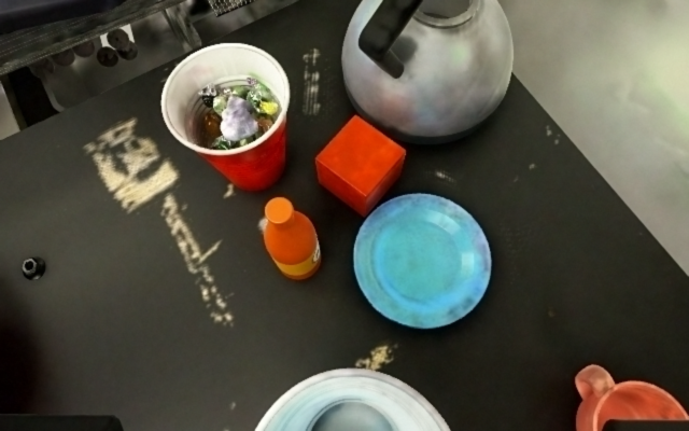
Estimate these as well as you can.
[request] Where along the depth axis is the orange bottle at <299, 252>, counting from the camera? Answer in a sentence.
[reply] Along the camera's viewing axis, the orange bottle at <299, 252> is 28.5cm out.
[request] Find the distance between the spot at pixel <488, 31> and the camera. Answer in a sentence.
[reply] The spot at pixel <488, 31> appears at a camera distance of 32.3cm.
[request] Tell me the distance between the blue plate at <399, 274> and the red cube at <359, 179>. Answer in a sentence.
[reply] The direct distance between the blue plate at <399, 274> and the red cube at <359, 179> works out to 7.5cm.
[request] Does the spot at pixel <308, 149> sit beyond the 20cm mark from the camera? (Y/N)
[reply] Y
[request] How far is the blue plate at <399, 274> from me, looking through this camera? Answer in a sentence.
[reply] From the viewpoint of this photo, the blue plate at <399, 274> is 33.9cm away.
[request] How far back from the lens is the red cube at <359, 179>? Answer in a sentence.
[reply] From where the picture was taken, the red cube at <359, 179> is about 32.4cm away.
